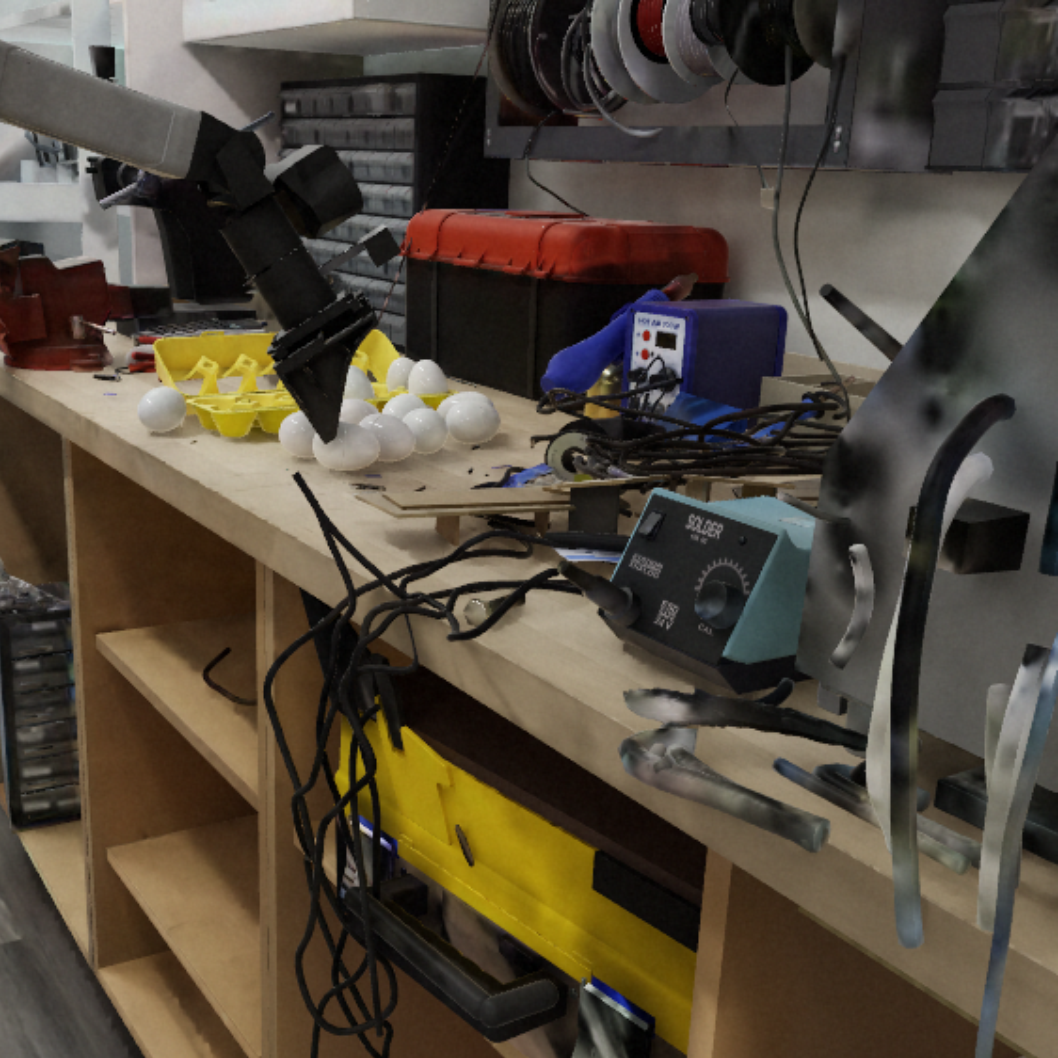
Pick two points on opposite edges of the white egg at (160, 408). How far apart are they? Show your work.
Physical size ≈ 5.0 cm
Opposite edges: (137, 408), (186, 408)
Size in the image = 186 − 137 = 49 px
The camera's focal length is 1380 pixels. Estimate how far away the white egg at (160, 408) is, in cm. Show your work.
Distance = focal length × physical size ÷ size in the image = 1380 × 5.0 ÷ 49 = 140.8 cm
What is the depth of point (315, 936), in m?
1.315
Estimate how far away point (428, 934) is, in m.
0.929
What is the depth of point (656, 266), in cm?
160.6
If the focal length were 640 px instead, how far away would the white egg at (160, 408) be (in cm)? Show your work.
Distance = focal length × physical size ÷ size in the image = 640 × 5.0 ÷ 49 = 65.3 cm
